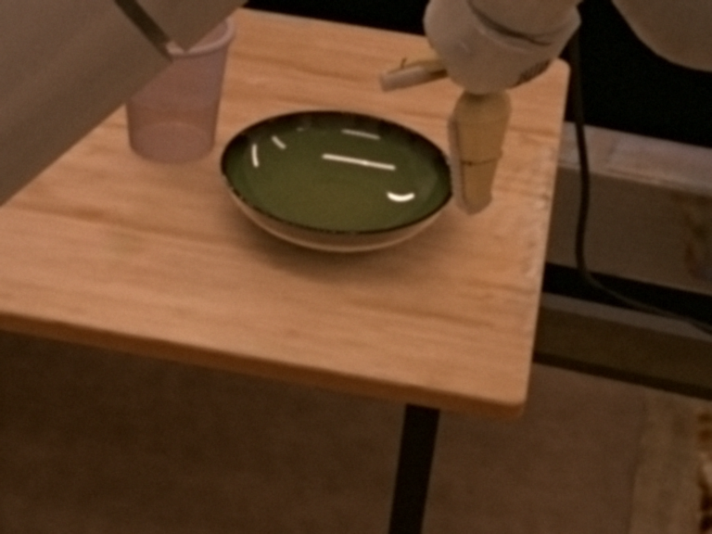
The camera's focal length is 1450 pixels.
(1) distance the green dish at (313, 182) and the spot at (680, 429)
Solution: 0.67 m
(2) Depth of the spot at (75, 475) from the viewer?
Solution: 1.57 m
(3) Is the gap between the camera and the green dish at (313, 182) smaller than 0.8 m?
Solution: no
(4) What depth does the camera see the spot at (353, 455) at?
Solution: 1.64 m
(5) What depth would a depth sensor at the camera report for the spot at (171, 444)?
Solution: 1.63 m
(6) Is the distance from the camera to the spot at (361, 170) smaller than the distance from the camera to the spot at (200, 484)?
Solution: yes
